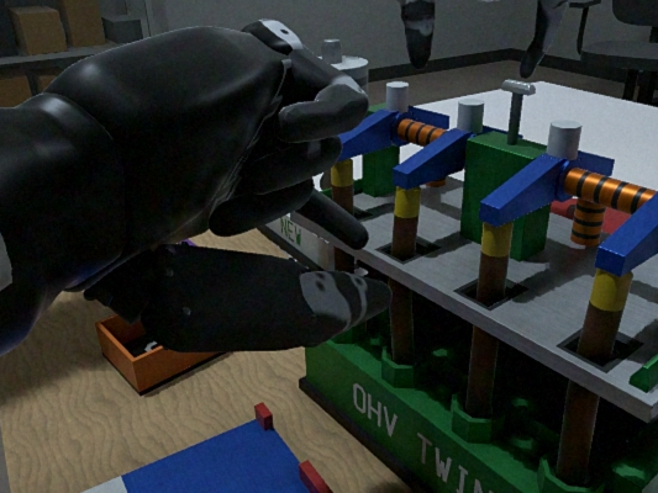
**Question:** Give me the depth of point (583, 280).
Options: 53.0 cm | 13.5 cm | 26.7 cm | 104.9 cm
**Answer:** 26.7 cm

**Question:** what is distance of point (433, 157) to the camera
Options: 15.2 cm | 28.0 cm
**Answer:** 28.0 cm

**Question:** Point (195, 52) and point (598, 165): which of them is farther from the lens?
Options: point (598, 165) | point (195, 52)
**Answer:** point (598, 165)

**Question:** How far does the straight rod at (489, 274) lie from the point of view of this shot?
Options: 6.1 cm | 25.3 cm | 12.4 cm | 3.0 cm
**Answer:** 25.3 cm

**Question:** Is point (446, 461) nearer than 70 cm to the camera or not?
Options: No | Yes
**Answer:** Yes

